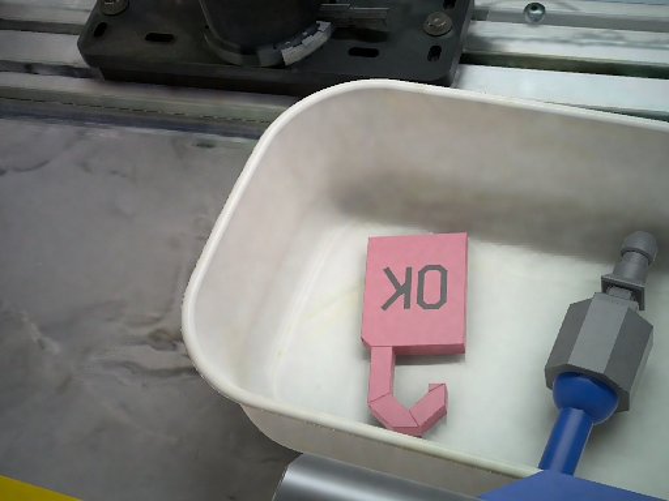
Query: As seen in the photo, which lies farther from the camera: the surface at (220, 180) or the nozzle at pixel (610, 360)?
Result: The surface at (220, 180)
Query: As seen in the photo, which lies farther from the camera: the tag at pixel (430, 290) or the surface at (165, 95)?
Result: The surface at (165, 95)
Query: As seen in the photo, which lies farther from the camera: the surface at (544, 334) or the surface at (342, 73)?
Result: The surface at (342, 73)
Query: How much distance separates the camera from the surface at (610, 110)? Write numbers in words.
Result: Sixty-one centimetres
